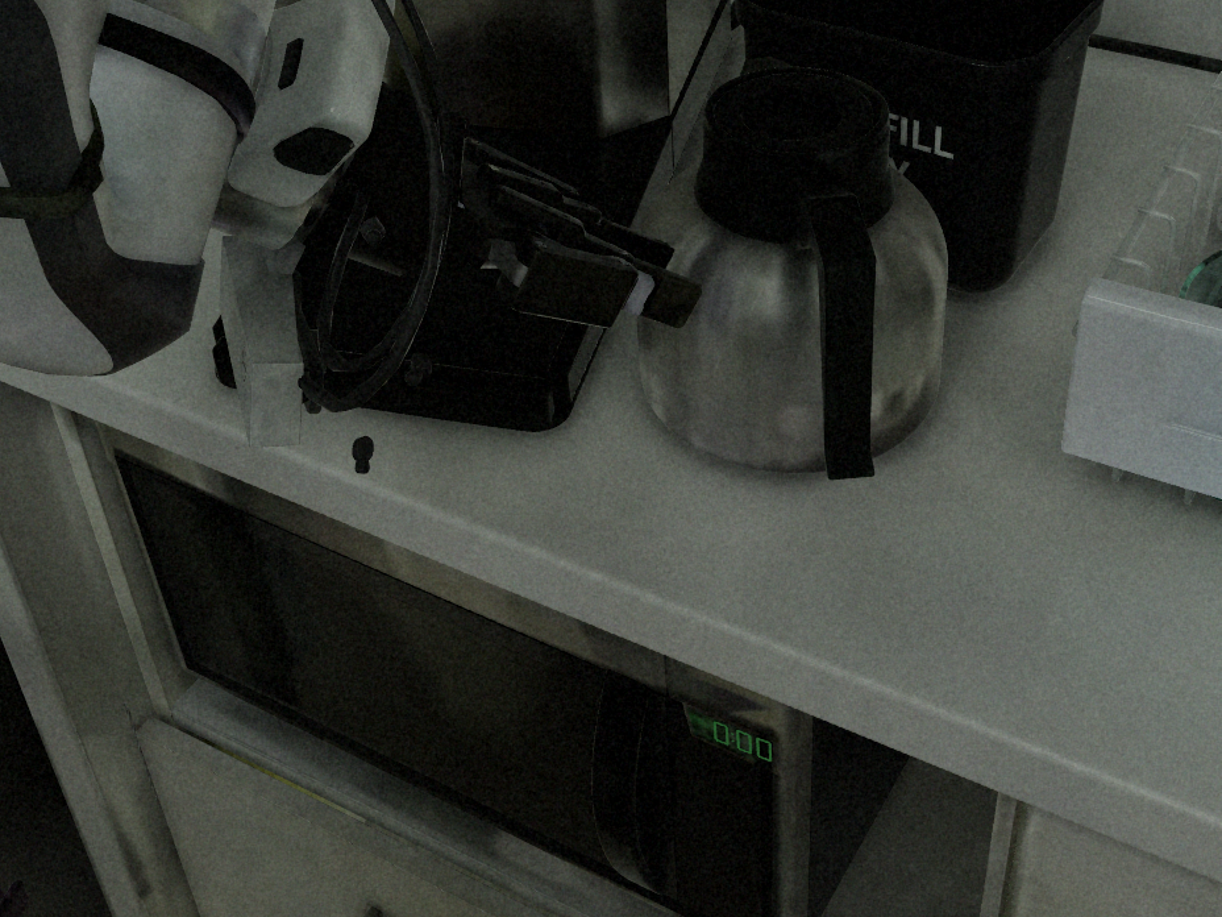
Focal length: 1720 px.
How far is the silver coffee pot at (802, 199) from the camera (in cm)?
88.5
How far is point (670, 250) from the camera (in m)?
0.79
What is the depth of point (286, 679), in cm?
122.6
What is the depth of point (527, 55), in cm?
105.9
